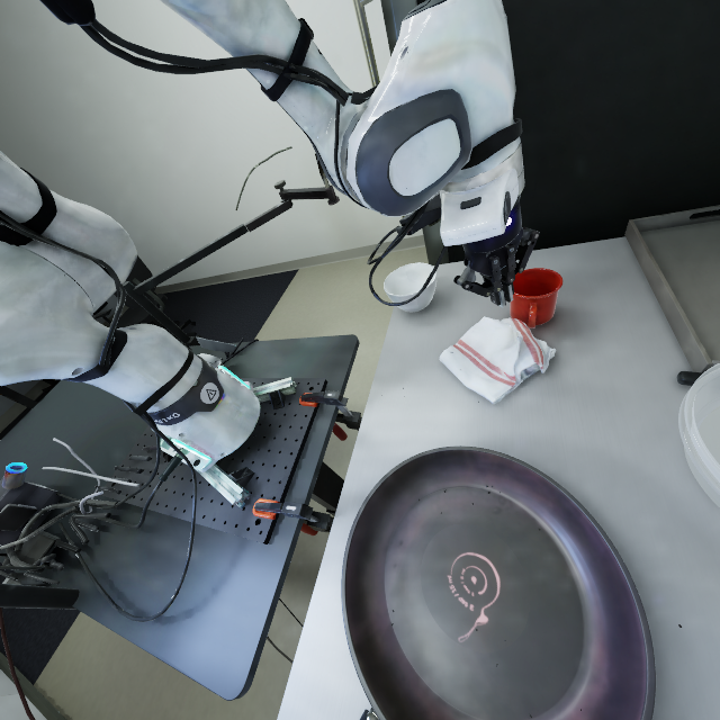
line length the tea towel seen at (x=498, y=359) to pixel (x=608, y=531) = 28.5 centimeters
line length pixel (x=514, y=630) to pixel (x=711, y=342) = 51.4 centimeters
line length pixel (x=176, y=675) to pixel (x=660, y=523) = 177.3 centimeters
line length pixel (x=693, y=561) to pixel (x=444, y=63) = 55.4 centimeters
depth reading for pixel (x=444, y=63) = 23.6 centimeters
front-most of the tea towel seen at (x=498, y=359), pixel (x=693, y=561) = Pixel (x=693, y=561)
depth to pixel (x=711, y=342) = 45.6 centimeters
deeper object, pixel (x=176, y=675) vs pixel (x=514, y=630) = Pixel (x=176, y=675)
